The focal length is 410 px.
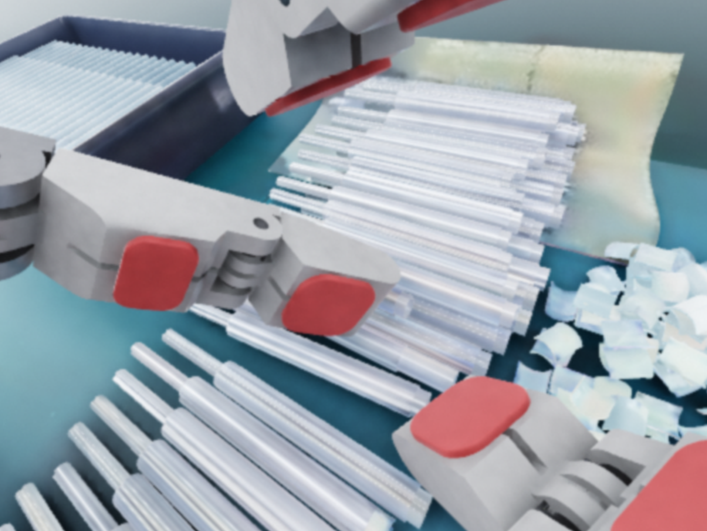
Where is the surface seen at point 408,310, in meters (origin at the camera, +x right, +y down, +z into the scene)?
(0.023, 0.018, 0.184)

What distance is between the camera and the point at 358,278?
14.8cm

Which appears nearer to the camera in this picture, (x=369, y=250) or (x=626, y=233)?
(x=369, y=250)

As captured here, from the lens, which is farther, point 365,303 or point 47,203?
point 365,303

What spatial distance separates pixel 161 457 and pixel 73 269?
0.263 feet

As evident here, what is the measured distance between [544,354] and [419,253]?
2.48 inches

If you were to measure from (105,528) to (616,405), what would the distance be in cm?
18.1

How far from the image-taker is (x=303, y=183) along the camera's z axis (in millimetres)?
233

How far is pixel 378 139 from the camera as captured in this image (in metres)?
0.24

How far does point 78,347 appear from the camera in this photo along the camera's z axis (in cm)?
20.4

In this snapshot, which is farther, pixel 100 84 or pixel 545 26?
pixel 545 26

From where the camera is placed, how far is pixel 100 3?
642mm

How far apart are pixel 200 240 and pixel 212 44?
0.26 metres

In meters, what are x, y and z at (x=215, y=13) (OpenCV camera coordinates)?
(-0.195, -0.355, 0.528)

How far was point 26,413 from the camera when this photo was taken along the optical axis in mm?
185

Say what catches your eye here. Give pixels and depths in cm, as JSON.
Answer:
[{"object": "small whitish fragment", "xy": [660, 412], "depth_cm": 15.7}, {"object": "translucent stepped tube", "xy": [198, 504], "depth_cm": 14.7}]

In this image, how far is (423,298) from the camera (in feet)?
0.61

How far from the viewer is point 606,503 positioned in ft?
0.31
